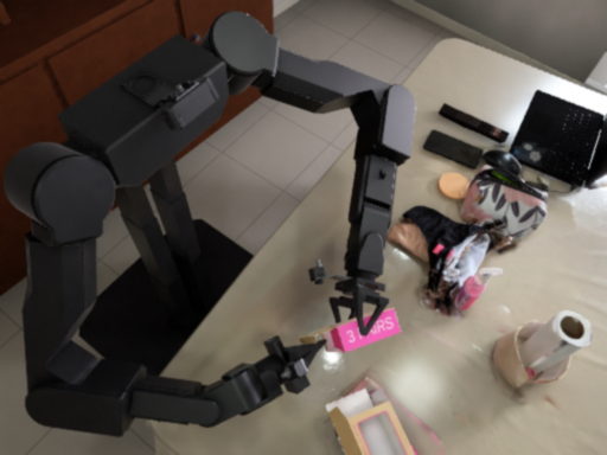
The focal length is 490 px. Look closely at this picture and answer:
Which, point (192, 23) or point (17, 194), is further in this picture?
point (192, 23)

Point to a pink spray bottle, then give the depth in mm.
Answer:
(475, 289), 1070 mm

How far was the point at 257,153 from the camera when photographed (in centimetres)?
244.7

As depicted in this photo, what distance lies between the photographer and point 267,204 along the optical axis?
2281 millimetres

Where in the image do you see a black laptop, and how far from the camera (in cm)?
[555, 140], 145.5 cm

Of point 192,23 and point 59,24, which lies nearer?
point 59,24

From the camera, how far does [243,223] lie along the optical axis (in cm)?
221.8

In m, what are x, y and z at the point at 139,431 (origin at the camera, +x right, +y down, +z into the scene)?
(-0.583, 0.727, 1.724)

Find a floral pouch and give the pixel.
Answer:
(494, 197)

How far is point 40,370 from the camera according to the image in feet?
2.62

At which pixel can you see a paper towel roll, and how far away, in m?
(557, 340), 0.932 m

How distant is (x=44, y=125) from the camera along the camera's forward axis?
5.437 feet

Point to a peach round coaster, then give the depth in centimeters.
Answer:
(447,187), 134.1 centimeters

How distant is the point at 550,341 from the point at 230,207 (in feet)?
5.18

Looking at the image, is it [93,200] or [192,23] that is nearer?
[93,200]

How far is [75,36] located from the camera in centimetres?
154.2

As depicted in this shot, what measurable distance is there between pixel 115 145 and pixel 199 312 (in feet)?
3.57

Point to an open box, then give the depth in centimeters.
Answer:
(345,333), 86.8 centimeters

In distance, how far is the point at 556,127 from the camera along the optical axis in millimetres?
1486

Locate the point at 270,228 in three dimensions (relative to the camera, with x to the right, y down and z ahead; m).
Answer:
(-0.149, 0.003, 2.211)

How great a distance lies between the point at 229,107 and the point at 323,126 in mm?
497

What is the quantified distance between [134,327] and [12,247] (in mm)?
620

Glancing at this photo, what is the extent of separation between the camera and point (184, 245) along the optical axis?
1335mm
